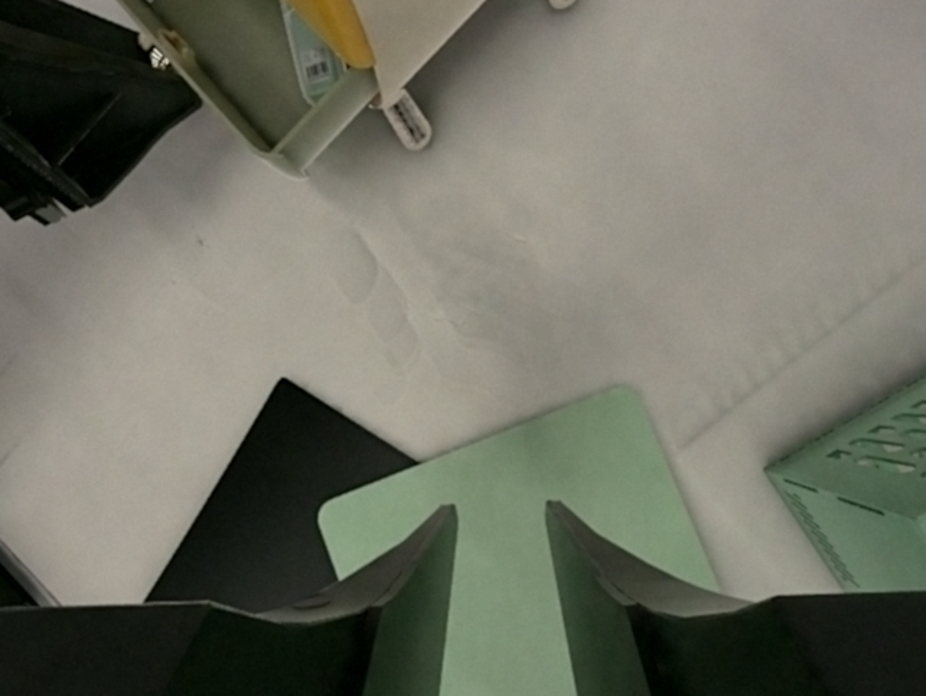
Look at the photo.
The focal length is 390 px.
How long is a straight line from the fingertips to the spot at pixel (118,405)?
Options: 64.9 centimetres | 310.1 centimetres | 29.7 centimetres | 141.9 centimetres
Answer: 29.7 centimetres
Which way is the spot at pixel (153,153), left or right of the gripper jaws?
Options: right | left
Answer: left
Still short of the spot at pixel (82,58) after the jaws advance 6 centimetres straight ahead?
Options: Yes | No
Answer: Yes
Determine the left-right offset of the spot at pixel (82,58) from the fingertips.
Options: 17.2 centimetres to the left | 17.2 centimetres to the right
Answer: 17.2 centimetres to the left
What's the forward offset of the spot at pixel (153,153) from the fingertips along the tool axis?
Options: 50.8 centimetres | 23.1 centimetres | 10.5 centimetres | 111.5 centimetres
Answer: 23.1 centimetres
